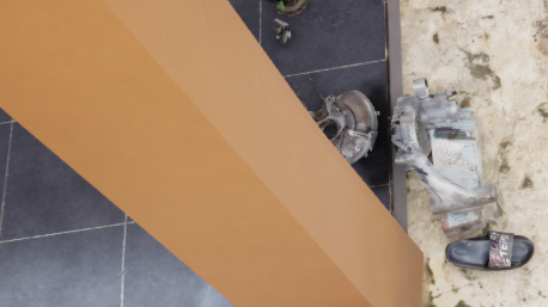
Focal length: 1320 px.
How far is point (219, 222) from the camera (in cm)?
282.7
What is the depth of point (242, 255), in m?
3.00
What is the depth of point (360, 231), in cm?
339.2
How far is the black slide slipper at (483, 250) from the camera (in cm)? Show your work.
Physical size ≈ 27.0 cm
Endpoints: (445, 250), (534, 250)
Size in pixels = 534 - 445 = 89 px
Depth = focal length × physical size / size in pixels = 1320 × 27.0 / 89 = 400.4 cm
